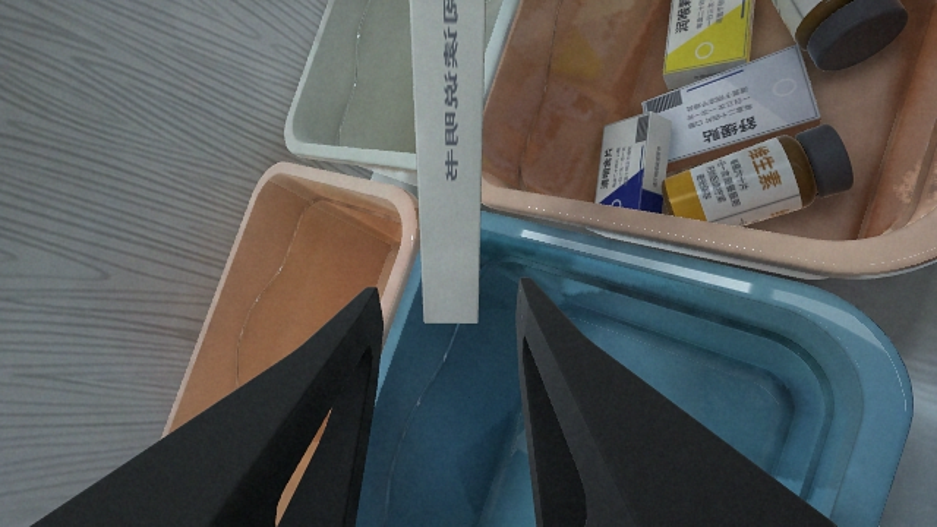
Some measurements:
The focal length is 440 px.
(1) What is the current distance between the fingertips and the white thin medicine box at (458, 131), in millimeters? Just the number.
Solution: 43
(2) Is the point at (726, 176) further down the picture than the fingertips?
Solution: No.
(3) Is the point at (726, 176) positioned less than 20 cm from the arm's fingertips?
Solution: No.
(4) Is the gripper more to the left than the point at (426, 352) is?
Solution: No.
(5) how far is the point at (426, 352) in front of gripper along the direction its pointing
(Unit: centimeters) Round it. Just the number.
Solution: 11
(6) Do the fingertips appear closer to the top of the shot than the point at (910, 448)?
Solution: Yes.
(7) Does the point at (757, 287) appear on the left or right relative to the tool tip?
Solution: right
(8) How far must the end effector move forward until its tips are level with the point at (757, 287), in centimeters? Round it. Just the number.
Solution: 4
